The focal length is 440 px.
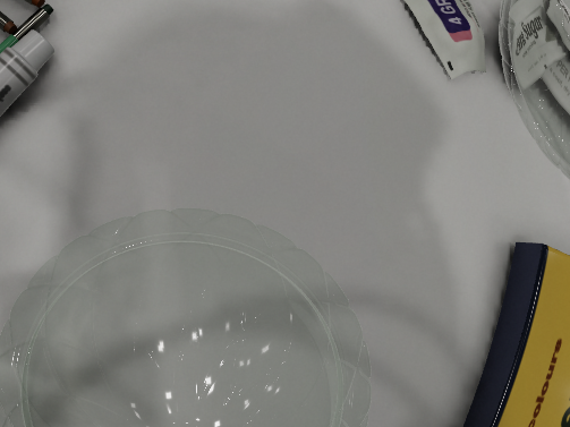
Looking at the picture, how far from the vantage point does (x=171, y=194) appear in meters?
0.135

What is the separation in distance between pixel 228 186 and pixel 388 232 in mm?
58

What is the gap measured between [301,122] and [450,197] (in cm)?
6.3

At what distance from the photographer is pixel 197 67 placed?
0.141 m

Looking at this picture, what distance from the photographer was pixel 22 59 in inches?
4.46

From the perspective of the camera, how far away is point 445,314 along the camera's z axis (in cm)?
15.6

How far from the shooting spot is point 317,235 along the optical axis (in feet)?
0.479

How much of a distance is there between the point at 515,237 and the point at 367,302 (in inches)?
2.92

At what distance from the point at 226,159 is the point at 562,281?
0.447ft

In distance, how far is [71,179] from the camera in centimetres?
12.8

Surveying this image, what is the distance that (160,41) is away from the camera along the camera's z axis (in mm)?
139

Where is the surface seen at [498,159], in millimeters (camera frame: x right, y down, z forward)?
(89, -24, 168)

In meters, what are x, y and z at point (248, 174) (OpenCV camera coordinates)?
(-0.012, -0.013, 0.142)

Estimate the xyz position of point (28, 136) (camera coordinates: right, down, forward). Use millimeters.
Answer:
(-83, -28, 126)

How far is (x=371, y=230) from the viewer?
0.151 metres

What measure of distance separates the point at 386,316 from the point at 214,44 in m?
0.111

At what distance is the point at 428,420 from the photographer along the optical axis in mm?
152
